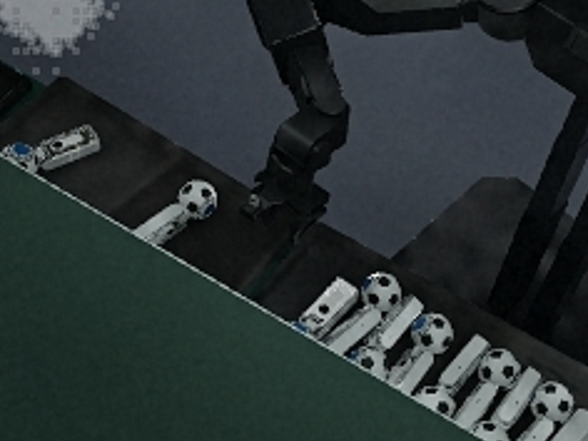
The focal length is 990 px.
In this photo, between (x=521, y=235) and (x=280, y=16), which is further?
(x=521, y=235)

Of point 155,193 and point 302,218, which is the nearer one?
point 302,218

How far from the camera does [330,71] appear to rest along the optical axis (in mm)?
1481

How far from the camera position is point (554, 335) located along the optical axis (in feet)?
7.132

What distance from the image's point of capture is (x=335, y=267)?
165.0 centimetres

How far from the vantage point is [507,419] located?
1451 mm

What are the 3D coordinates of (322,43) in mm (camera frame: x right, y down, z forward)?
(45, -270, 1529)

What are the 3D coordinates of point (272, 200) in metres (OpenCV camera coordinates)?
(-0.030, -0.029, 1.450)

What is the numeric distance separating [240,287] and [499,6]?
0.592 metres

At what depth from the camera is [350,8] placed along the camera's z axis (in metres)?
1.582

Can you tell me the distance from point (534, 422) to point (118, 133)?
87.9cm

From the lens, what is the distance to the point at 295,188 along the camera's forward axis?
1460 millimetres

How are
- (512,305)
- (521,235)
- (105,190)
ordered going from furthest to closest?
(512,305)
(521,235)
(105,190)

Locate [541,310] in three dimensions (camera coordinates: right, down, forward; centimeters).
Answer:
(52.3, 18.9, 207.7)

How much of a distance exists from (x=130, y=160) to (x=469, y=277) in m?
0.876

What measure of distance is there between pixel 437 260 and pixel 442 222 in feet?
0.355

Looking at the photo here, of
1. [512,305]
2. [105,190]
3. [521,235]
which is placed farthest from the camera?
[512,305]

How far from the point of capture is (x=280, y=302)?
1.605 m

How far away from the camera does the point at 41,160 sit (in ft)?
5.637

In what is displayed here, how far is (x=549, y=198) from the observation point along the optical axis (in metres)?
1.858

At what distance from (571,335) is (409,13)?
0.964 meters

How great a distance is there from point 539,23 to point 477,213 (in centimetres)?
94.8
